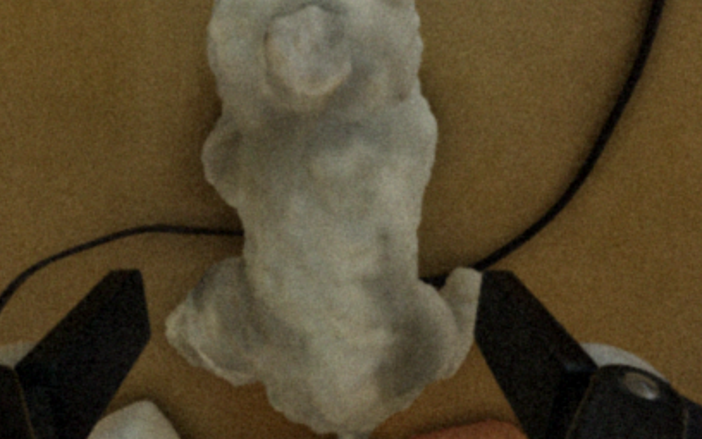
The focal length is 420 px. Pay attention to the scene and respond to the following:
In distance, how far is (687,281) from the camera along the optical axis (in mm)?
221

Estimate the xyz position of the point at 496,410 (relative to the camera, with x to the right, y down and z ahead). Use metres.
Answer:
(0.080, 0.107, 0.245)

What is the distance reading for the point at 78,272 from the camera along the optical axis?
203 mm

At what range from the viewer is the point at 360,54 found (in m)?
0.103

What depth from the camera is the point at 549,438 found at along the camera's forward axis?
0.079 m

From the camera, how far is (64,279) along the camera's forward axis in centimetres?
20.4

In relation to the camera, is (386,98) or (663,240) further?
(663,240)

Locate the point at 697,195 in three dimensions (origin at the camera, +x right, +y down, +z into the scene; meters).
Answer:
(0.158, -0.012, 0.204)

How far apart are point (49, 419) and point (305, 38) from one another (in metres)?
0.085

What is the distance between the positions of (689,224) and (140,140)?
25.8cm

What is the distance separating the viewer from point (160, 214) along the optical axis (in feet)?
0.637

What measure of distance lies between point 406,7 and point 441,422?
0.734 ft

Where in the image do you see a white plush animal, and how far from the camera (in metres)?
(327, 57), 0.088 metres

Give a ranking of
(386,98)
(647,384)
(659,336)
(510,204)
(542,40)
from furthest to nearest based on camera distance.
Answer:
(659,336)
(510,204)
(542,40)
(386,98)
(647,384)

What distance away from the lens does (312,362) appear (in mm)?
128

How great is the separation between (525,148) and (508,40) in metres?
0.047

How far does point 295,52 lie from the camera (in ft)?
0.283

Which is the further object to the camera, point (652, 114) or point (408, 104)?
point (652, 114)
